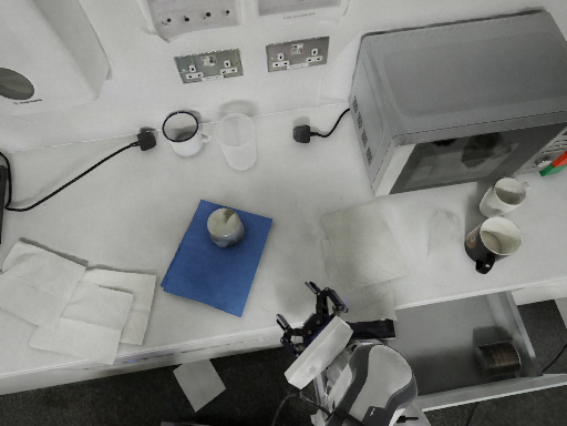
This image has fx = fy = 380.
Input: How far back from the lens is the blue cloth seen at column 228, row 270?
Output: about 913 millimetres
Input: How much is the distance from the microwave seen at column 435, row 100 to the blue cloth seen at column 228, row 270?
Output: about 585 millimetres
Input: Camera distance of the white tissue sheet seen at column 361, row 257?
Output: about 917 millimetres
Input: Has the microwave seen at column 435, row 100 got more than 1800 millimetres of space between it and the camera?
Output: nope
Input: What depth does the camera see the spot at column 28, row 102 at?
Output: about 719 millimetres
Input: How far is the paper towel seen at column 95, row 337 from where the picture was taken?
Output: about 864 millimetres
